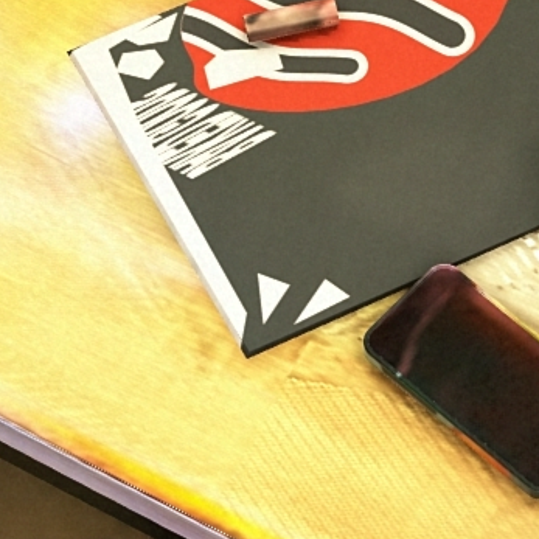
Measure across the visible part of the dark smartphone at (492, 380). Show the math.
Physical span ~ 7.4 cm
Edge pixels: (451, 430), (534, 331)
Apparent span = sqrt((534 - 451)**2 + (430 - 331)**2) = 129 px
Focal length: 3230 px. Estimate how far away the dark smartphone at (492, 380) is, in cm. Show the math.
Depth = focal length * physical span / apparent span = 3230 * 7.4 / 129 = 185.3 cm
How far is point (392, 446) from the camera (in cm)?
175.2
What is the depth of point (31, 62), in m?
1.860
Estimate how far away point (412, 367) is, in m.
1.756
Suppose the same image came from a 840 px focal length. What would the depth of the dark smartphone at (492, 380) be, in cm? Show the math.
Depth = focal length * physical span / apparent span = 840 * 7.4 / 129 = 48.2 cm
